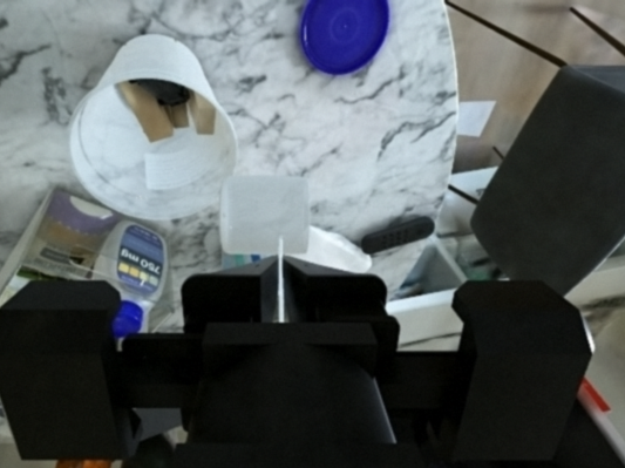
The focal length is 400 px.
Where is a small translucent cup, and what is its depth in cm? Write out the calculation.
Pixel: (277, 199)
Opposite edges: (222, 248), (308, 248)
Apparent size = 308 - 222 = 86 px
Actual size ≈ 4.7 cm
Depth = focal length * actual size / apparent size = 400 * 4.7 / 86 = 21.9 cm
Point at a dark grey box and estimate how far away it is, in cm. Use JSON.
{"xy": [570, 155], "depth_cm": 73.5}
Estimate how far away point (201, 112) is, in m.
0.325
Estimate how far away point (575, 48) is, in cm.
127.4
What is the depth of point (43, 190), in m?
0.431
